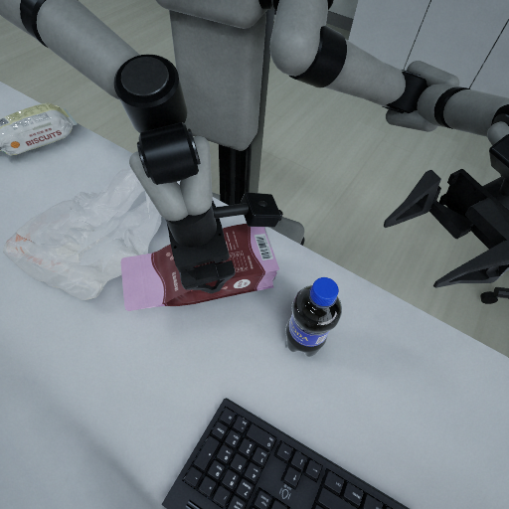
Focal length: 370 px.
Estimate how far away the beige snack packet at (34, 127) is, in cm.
75.8
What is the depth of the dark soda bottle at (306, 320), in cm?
45.1
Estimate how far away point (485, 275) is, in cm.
41.2
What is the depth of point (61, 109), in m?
0.780
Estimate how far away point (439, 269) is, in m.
1.548
